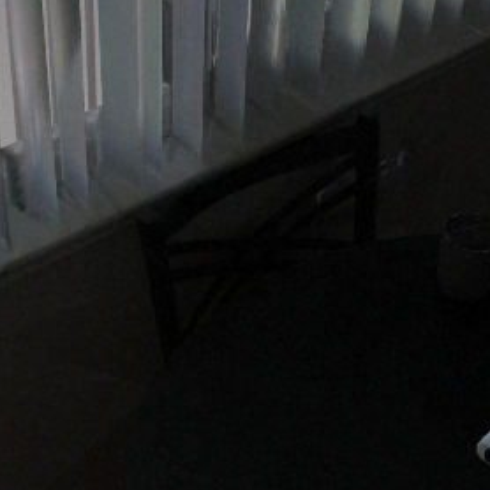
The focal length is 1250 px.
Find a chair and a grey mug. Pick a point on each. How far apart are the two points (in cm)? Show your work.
Chair: pixel (170, 219), depth ≈ 178.8 cm
Grey mug: pixel (459, 242), depth ≈ 183.5 cm
Gap across the image ≈ 42.8 cm
Depth gap = 183.5 - 178.8 = 4.7 cm
Straight-line distance = √(gap across the image² + depth gap²) = √(42.8² + 4.7²) = 43.1 cm
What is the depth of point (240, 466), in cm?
159.0
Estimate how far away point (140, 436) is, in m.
1.63
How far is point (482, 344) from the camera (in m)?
1.76
